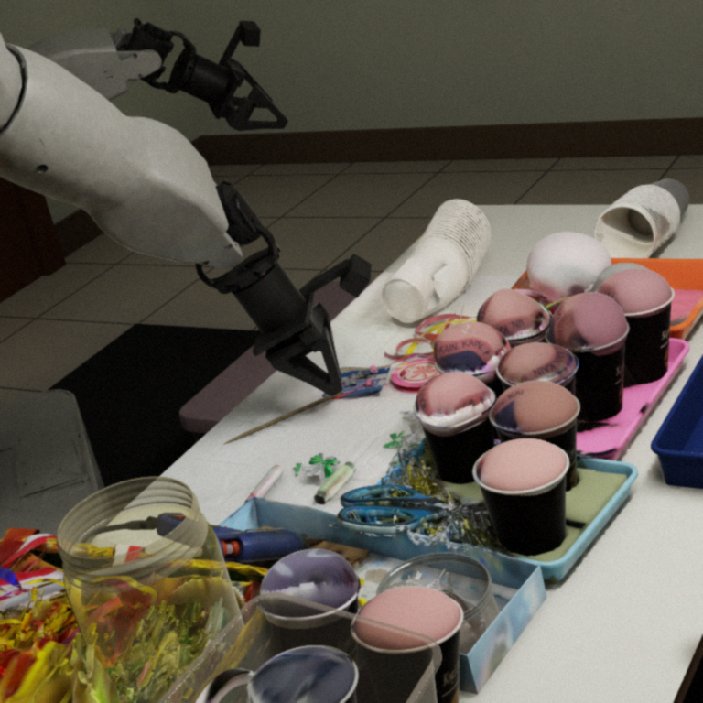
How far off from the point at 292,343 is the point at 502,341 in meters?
0.22

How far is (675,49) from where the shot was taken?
9.756ft

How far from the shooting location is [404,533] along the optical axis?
3.677ft

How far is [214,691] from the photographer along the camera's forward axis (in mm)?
876

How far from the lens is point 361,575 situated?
3.712 feet

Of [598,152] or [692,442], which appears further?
[598,152]

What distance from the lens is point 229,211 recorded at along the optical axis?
4.179 feet

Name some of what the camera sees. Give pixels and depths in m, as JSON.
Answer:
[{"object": "black cup", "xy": [537, 514], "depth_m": 1.053}]

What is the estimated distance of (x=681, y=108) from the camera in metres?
3.03

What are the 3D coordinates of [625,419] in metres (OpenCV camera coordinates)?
(0.270, 0.067, 1.276)

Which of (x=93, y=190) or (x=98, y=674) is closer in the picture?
(x=98, y=674)

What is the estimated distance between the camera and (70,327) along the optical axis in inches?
112.71

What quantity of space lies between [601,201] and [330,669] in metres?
2.17

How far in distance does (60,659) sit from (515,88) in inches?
97.40

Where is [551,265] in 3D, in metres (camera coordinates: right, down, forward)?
(0.221, -0.094, 1.429)

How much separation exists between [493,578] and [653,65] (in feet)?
7.20

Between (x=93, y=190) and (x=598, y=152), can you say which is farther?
(x=598, y=152)

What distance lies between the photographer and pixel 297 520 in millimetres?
1198
